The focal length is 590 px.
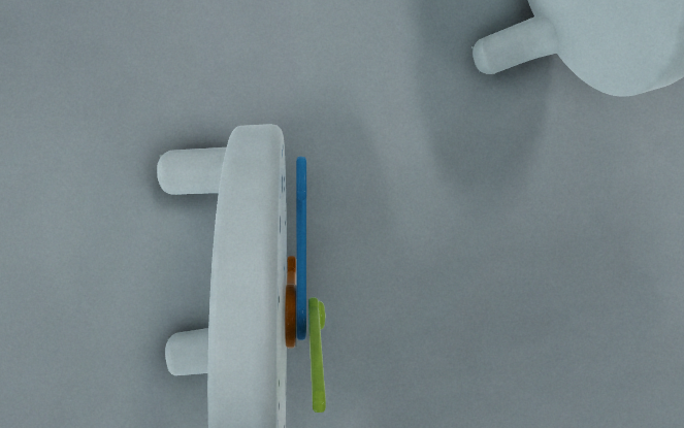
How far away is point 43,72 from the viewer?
0.508ft

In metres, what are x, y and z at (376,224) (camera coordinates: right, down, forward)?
(0.011, 0.003, 0.203)

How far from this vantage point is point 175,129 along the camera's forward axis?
0.563 ft

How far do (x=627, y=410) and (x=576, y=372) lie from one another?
0.034 m

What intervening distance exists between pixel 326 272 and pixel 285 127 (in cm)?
5.1

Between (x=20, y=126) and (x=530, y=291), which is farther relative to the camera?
(x=530, y=291)

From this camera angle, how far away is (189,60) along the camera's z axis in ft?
0.553

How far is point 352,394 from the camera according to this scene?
0.213 metres

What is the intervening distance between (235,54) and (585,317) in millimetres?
171

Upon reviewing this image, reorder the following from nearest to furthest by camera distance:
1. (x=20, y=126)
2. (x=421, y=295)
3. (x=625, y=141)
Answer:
1. (x=20, y=126)
2. (x=421, y=295)
3. (x=625, y=141)

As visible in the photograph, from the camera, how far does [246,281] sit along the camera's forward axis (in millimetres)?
102

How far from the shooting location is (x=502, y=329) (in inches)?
9.13

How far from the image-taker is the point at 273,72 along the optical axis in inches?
7.04

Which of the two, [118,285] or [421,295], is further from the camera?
[421,295]

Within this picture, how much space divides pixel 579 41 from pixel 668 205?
0.337 ft

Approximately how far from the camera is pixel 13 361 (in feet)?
0.554

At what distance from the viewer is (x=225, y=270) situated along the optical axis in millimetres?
102

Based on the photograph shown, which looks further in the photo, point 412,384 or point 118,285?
point 412,384

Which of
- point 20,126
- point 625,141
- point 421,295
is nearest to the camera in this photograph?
point 20,126

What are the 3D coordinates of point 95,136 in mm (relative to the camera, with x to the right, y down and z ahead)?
(-72, -23, 164)

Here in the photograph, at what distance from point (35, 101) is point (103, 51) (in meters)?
0.023

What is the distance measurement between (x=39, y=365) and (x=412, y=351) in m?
0.122

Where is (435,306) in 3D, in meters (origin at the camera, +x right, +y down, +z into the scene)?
(0.032, 0.032, 0.219)
